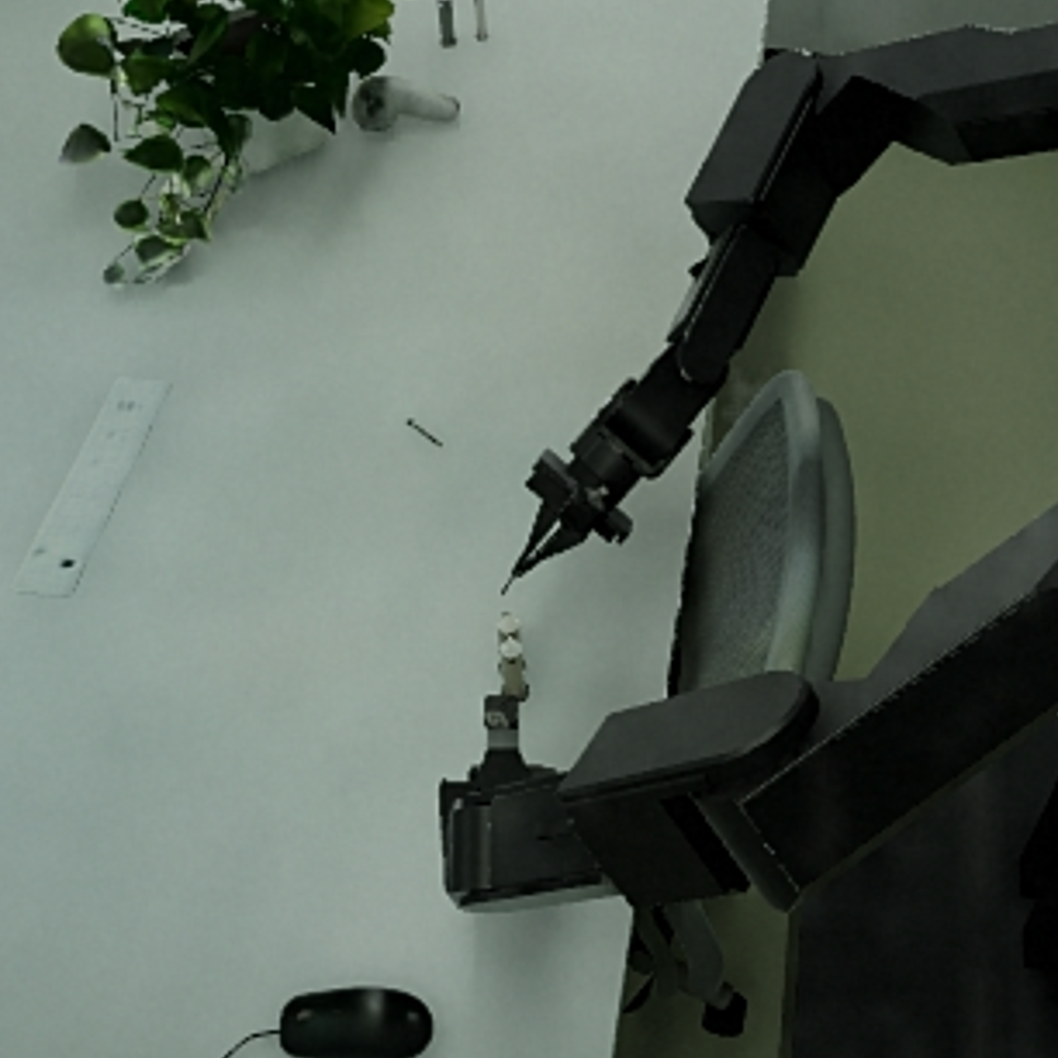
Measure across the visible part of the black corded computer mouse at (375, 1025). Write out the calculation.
Physical size ~ 11.7 cm
Edges: (280, 1025), (434, 1025)
Size in pixels = 434 - 280 = 154 px
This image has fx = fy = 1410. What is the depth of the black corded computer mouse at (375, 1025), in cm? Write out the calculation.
Distance = focal length * physical size / size in pixels = 1410 * 11.7 / 154 = 107.1 cm
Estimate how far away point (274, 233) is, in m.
1.704
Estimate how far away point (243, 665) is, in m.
1.313
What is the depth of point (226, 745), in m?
1.259
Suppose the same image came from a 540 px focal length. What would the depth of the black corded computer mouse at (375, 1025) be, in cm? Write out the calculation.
Distance = focal length * physical size / size in pixels = 540 * 11.7 / 154 = 41.0 cm
